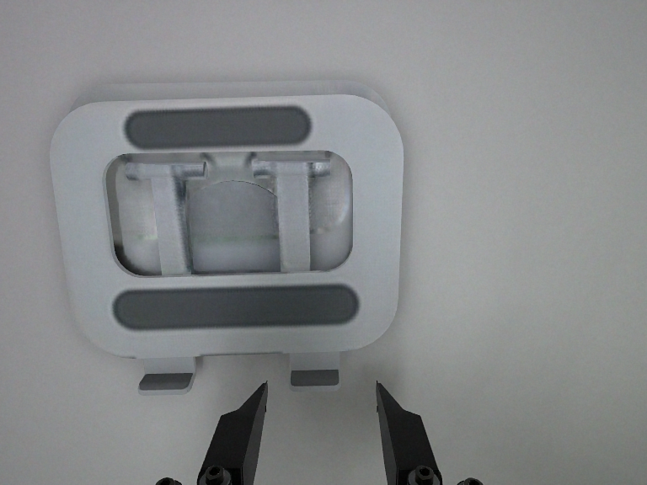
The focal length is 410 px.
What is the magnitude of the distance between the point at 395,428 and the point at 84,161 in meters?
0.164

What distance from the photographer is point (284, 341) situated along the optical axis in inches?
7.72

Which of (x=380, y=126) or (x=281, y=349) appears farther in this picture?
(x=281, y=349)

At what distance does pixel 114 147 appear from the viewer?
174 millimetres

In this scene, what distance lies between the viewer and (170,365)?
19.8cm

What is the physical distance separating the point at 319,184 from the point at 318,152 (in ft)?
0.048

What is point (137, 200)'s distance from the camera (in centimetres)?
19.2

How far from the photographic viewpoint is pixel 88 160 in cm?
17.5

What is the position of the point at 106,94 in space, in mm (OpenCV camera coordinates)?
(-96, -65, 181)

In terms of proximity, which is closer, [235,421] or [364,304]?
[235,421]

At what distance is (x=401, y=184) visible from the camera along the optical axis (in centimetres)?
18.0

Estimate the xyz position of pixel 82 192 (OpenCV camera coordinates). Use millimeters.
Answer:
(-105, -22, 178)

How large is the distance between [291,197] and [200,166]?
42 millimetres

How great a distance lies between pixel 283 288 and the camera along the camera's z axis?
0.190 meters

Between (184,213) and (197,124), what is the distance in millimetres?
40

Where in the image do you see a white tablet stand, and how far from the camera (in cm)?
(200,180), 19.0 cm

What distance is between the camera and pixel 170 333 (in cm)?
19.4

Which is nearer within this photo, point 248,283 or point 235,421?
point 235,421
